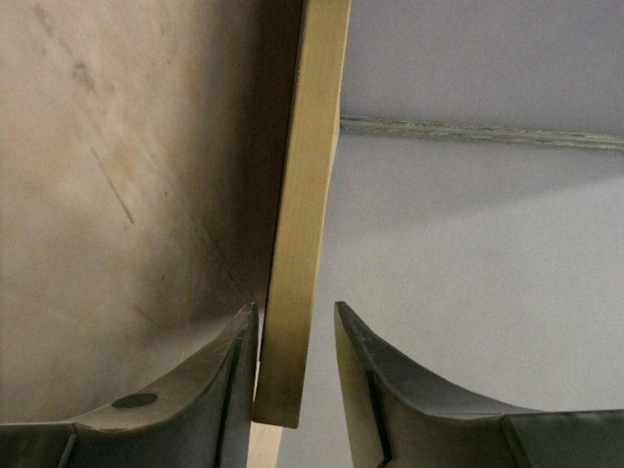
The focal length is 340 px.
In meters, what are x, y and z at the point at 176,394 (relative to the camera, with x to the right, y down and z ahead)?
(-0.027, 0.032, 0.069)

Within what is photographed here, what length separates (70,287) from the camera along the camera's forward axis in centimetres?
10.6

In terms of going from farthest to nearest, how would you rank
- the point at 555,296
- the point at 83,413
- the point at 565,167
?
1. the point at 565,167
2. the point at 555,296
3. the point at 83,413

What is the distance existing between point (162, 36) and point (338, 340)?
0.458 feet

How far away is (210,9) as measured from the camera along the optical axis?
0.561 ft

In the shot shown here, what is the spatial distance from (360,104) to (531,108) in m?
0.408

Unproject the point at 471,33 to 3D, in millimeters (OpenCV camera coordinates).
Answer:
(327, -410, 700)

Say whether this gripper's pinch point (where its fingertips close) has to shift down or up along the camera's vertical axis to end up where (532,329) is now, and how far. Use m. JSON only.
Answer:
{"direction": "down", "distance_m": 0.154}

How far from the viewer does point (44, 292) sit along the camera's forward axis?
3.85 inches

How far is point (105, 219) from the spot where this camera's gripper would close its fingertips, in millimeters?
75

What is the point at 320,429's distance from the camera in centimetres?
57.7

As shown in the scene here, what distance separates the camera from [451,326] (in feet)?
2.144

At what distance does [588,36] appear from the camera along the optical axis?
2.189ft

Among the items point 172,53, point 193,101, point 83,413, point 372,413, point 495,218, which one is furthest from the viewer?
point 495,218

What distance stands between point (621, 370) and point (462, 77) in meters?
0.653

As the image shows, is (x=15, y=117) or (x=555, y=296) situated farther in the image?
(x=555, y=296)

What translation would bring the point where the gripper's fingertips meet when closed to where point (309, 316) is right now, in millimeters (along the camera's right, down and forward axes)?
(5, 5, -11)

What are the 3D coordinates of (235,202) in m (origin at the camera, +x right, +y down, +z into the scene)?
(-0.052, -0.021, 0.233)

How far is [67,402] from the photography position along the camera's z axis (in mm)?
110

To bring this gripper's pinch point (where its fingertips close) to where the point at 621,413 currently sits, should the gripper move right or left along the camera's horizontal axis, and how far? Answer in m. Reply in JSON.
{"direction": "right", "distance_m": 0.035}

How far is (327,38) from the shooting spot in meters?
0.138

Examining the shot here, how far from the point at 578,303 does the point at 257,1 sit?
758mm

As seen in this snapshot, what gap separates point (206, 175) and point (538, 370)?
26.64 inches

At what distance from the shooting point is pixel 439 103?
33.43 inches

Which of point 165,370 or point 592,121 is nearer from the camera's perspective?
point 165,370

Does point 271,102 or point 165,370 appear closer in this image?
point 165,370

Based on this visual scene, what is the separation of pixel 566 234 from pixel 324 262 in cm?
52.9
